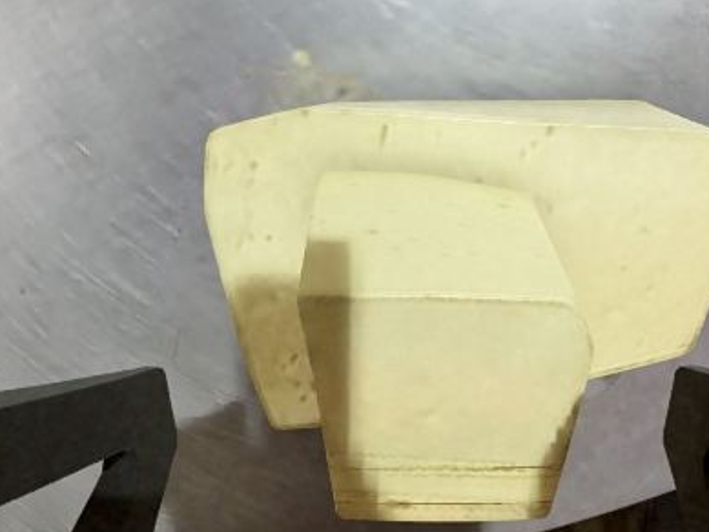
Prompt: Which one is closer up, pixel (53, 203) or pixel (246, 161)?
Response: Pixel (246, 161).

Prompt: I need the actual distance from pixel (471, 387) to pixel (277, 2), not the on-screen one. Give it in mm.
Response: About 151mm.

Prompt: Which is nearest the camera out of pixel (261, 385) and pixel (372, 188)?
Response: Pixel (372, 188).

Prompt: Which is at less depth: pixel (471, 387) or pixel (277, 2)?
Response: Pixel (471, 387).

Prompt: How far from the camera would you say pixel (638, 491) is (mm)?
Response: About 260mm.

